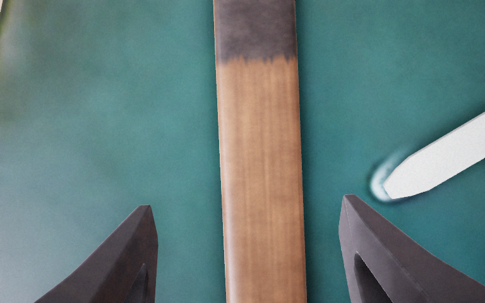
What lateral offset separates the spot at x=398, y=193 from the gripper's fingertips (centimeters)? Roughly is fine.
right: 5 centimeters
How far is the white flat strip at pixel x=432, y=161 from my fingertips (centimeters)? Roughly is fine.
~7 centimeters
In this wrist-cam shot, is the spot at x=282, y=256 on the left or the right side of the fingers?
right
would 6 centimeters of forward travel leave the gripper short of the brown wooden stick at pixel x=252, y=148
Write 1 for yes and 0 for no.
0
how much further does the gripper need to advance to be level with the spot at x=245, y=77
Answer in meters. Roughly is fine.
~0.04 meters
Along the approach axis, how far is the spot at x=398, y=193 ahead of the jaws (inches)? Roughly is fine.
~1 inch
